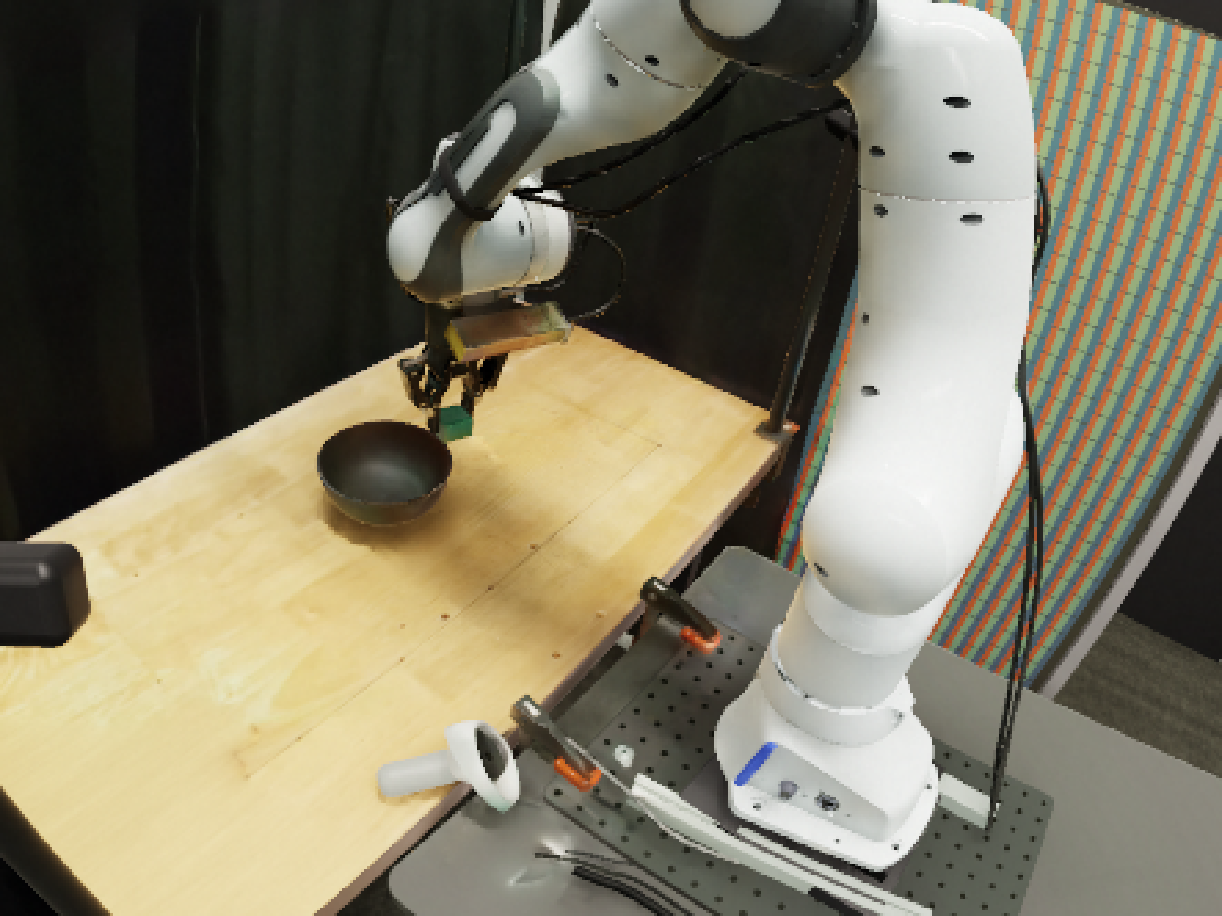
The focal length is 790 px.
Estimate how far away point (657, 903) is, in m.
0.551
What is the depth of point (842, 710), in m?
0.545
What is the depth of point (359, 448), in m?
1.004
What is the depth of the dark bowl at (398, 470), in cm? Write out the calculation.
Actual span ~ 16.6 cm
Edge pixels: (317, 473), (449, 473)
Span in pixels = 449 - 317 = 132 px
Depth = focal length * actual span / span in pixels = 790 * 16.6 / 132 = 99.3 cm
